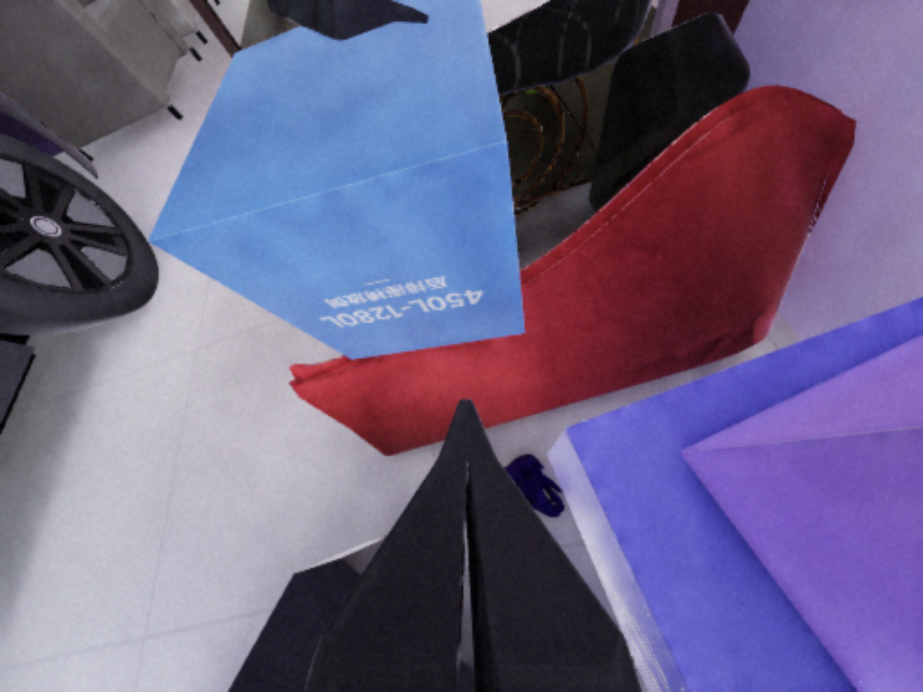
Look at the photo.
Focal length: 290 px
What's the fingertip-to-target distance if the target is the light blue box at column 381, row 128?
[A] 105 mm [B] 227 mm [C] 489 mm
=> [B]
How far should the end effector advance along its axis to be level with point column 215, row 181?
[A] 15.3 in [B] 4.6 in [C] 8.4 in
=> [C]
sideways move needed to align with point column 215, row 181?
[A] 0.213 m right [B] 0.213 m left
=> [B]
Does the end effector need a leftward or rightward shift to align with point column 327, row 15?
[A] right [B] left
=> [B]
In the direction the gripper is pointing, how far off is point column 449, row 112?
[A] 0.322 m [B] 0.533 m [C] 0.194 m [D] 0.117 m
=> [C]
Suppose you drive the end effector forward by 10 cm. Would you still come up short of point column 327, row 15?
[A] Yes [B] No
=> [A]
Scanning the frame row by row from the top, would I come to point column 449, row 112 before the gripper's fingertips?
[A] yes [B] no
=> [A]
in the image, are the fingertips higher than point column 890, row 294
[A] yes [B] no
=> [B]
